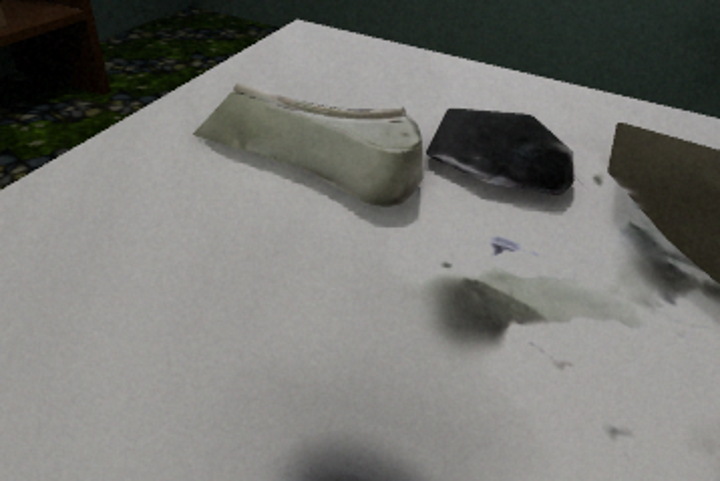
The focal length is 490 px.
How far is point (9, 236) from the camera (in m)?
0.257
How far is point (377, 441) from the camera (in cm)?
19.8
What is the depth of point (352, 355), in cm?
22.8
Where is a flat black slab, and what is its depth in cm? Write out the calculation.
Location: (523, 145)
Edge pixels: (434, 136), (573, 160)
Apparent size = √((573 - 434)² + (160 - 136)²) = 141 px
Real size ≈ 11.0 cm
Distance from the camera = focal length × real size / apparent size = 490 × 11.0 / 141 = 38.2 cm
